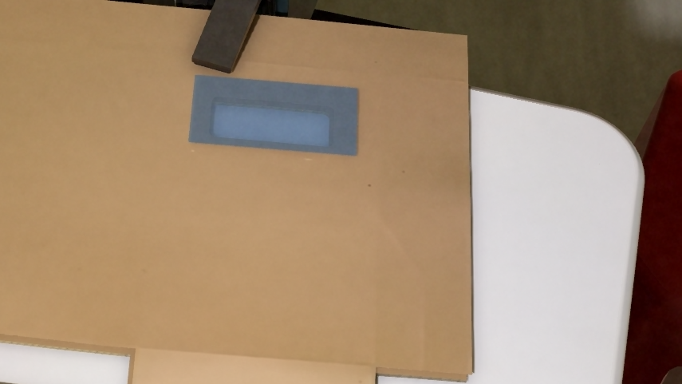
What length does the blue rectangular sheet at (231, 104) have? In metres, please. Leave out the unit. 0.095
